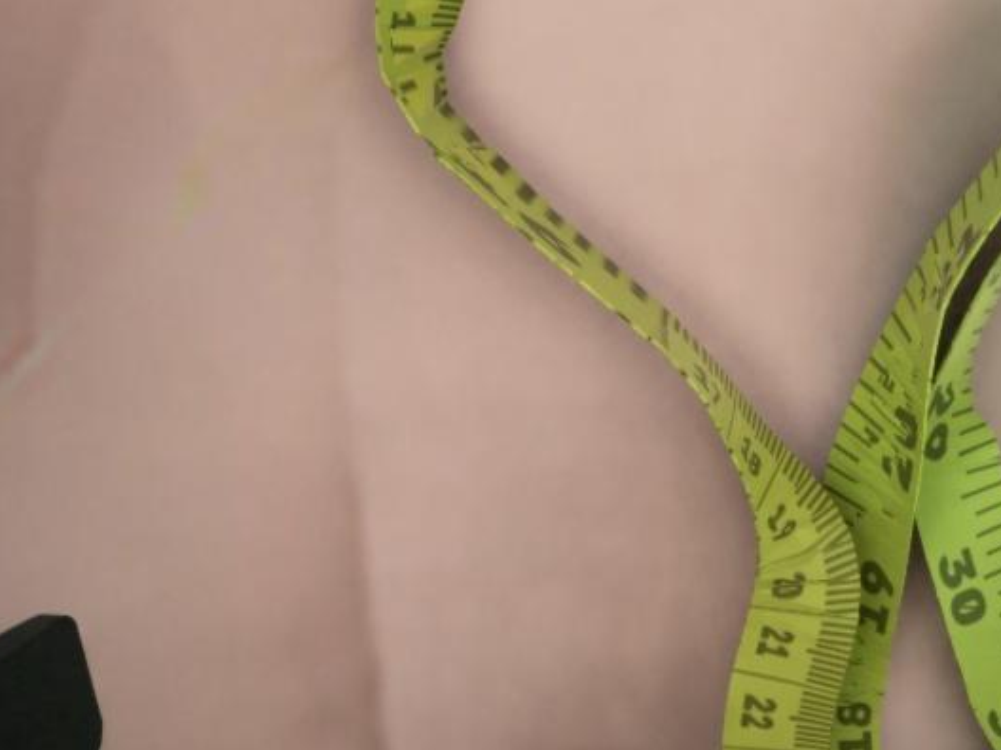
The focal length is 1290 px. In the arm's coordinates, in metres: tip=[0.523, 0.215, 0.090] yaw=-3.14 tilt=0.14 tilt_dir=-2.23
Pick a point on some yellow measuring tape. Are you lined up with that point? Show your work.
Yellow measuring tape: at (806, 618)
Where the gripper would land: (644, 377)
Offset right in the image ≈ 0.020 m
Offset up in the image ≈ -0.028 m
Image right, in the arm's axes = (cos(yaw), sin(yaw)) = (cos(-3.14), sin(-3.14)) = (-1.000, -0.002)
Image up, in the arm's axes = (-sin(yaw), cos(yaw)) = (0.002, -1.000)
Move = offset right × image right + offset up × image up = 0.020 × (-1.000, -0.002) + (-0.028) × (0.002, -1.000) = (-0.020, 0.028) m
New position = tip + move = (0.523, 0.215) + (-0.020, 0.028) = (0.503, 0.243) m
Distance to move = √((-0.020)² + 0.028²) = 0.034 m
Lined up (within 0.02 m)? 0.034 ≥ 0.02, so no
